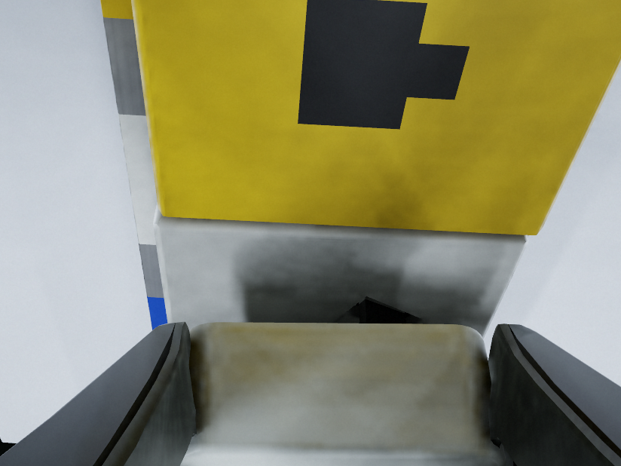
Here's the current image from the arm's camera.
The front-to-back separation from pixel column 238, row 127 back to pixel column 617, row 106 is 2.6 inches.
The front-to-back separation from pixel column 261, row 369 back to pixel column 98, row 338 is 4.9 inches.
The front-to-back separation from pixel column 593, row 102 back to pixel column 396, row 317 is 1.1 inches.
Pixel column 430, row 233 has a depth from the camera of 3.3 inches.
The vector from pixel column 617, row 106 to pixel column 238, row 127 has a length of 3.7 inches.
A string stretched from pixel column 98, row 338 to pixel column 593, row 102 would measure 6.4 inches.
Pixel column 261, row 369 and pixel column 396, row 317 are 1.0 inches apart.
